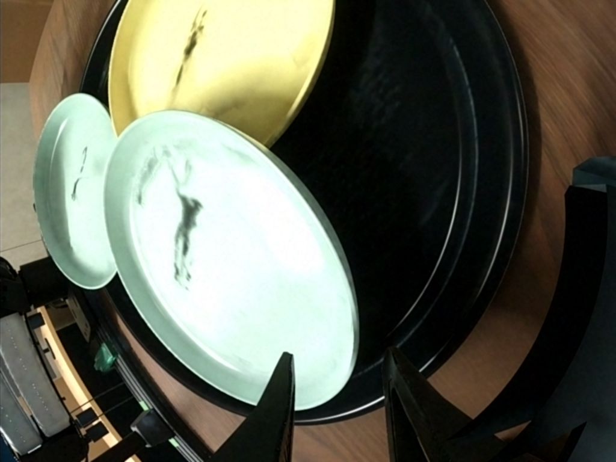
How far back is the pale green dirty plate seen at (x=198, y=222) relative to the spot at pixel (x=418, y=206), as seen by the camera?
1: 3.1 cm
2: 1.5 cm
1
Could you check if the spot at pixel (x=295, y=180) is closer to the camera than 24 cm?
1: Yes
2: No
1
the depth at the spot at pixel (x=446, y=4)?
1: 7.9 cm
2: 12.7 cm
1
From where the camera is, is the spot at pixel (x=3, y=159) the more distant one compared to the spot at pixel (x=449, y=414)?
1: Yes
2: No
1
Is it the spot at pixel (x=455, y=5) or the spot at pixel (x=270, y=321) that's farther from the camera?
1: the spot at pixel (x=455, y=5)
2: the spot at pixel (x=270, y=321)
2
Give the 3D distance separating the pale green dirty plate seen at (x=198, y=222) and the spot at pixel (x=455, y=5).
1: 15.6 cm
2: 9.8 cm
1
How long would a straight line from the spot at pixel (x=418, y=206) to the spot at pixel (x=446, y=4) be?
1: 5.1 cm
2: 8.6 cm
2
